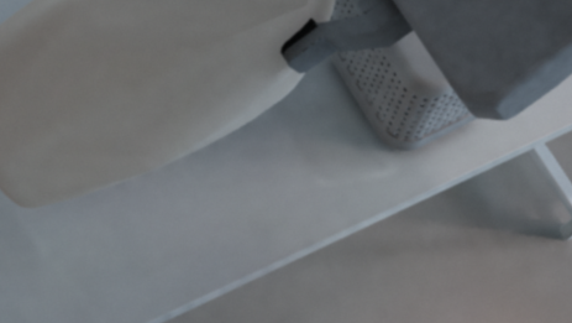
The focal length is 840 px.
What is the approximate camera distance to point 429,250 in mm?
1248

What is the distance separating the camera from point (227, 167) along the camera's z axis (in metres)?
0.454

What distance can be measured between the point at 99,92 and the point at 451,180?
0.727 ft

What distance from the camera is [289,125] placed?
1.532 ft

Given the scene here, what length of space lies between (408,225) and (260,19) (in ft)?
3.209

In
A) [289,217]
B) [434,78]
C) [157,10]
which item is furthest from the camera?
[289,217]

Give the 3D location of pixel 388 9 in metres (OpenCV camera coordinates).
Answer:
(0.037, -0.055, 0.308)

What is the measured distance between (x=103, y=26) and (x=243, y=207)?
167mm

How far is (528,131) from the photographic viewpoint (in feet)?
1.567

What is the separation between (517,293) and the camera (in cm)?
123.4

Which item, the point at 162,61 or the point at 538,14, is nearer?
the point at 538,14

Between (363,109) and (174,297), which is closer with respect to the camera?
(174,297)

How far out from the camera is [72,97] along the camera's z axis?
0.313 metres

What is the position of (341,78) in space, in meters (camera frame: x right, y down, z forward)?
(0.032, -0.047, 0.481)

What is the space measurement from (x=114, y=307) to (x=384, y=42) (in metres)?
0.198

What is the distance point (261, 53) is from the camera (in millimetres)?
322

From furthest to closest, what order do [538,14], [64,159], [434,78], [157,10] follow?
[434,78] → [64,159] → [157,10] → [538,14]

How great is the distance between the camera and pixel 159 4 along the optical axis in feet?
1.002

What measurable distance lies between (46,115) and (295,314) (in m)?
0.917

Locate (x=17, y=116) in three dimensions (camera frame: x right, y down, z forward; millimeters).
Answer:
(-101, -17, 313)

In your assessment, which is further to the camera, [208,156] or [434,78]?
[208,156]

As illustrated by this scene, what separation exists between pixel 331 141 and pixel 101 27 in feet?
0.624

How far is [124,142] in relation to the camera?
13.03 inches
